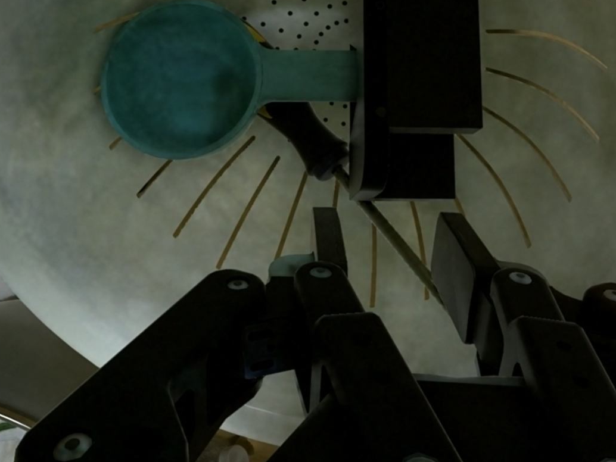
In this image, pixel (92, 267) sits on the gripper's left.
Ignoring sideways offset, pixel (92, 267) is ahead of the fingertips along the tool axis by 60 millimeters.
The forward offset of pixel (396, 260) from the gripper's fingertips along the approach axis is 114 millimeters.
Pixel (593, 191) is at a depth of 212 millimeters.
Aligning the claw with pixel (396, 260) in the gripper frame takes 30 millimeters right and 71 millimeters down.
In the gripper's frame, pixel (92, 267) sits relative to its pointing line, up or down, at 45 millimeters down.
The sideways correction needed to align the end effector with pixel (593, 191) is 88 millimeters right.
